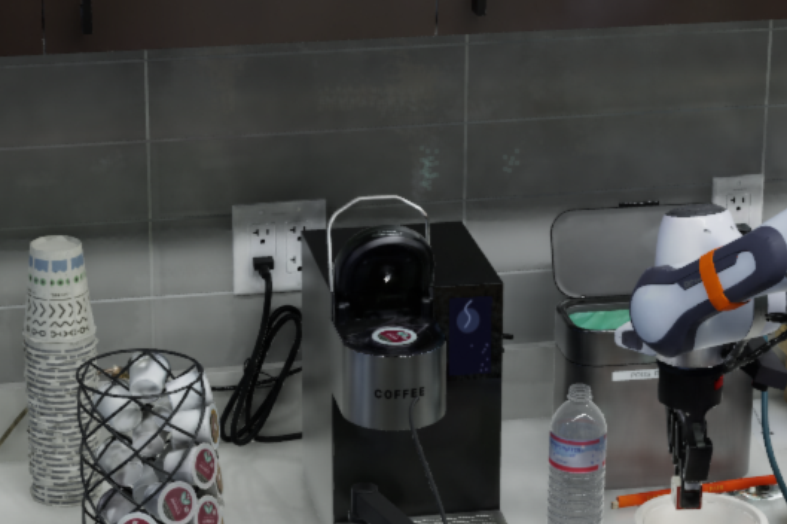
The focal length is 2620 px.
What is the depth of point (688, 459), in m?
2.96
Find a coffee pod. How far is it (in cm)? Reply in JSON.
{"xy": [183, 505], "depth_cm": 287.2}
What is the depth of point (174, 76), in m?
3.22
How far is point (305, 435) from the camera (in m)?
3.24
